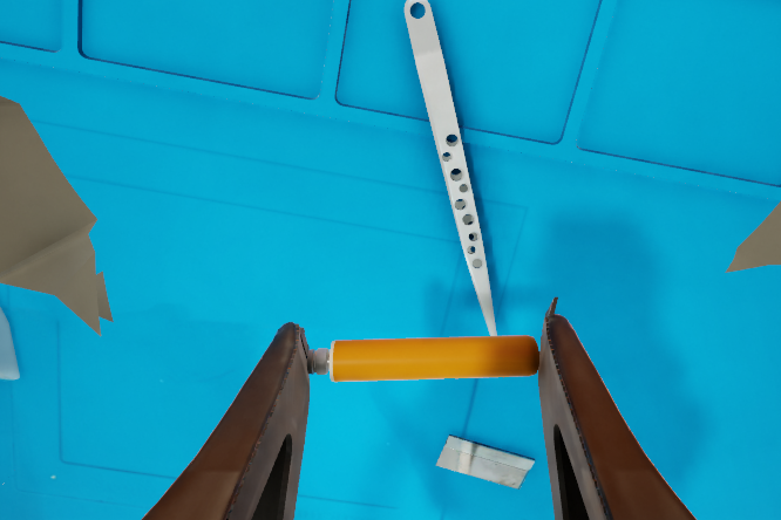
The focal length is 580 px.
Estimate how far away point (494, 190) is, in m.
0.21
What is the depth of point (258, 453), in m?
0.09
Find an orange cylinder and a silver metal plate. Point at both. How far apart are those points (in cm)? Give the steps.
Orange cylinder: at (523, 349), depth ≈ 11.6 cm
Silver metal plate: at (466, 450), depth ≈ 24.3 cm
Difference across the image ≈ 7.9 cm
Depth difference = 24.3 - 11.6 = 12.7 cm
Total distance = √(difference across the image² + depth difference²) = √(7.9² + 12.7²) = 15.0 cm
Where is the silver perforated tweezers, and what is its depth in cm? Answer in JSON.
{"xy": [426, 27], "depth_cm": 18.5}
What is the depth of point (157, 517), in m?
0.08
